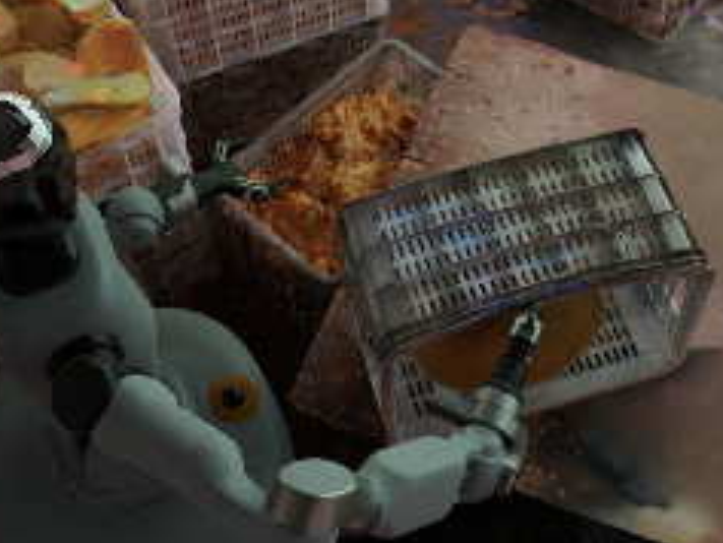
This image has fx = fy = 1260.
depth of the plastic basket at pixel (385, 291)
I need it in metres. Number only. 1.89
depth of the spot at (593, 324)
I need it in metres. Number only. 2.08
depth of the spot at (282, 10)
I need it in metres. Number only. 2.54
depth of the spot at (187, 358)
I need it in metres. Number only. 2.28
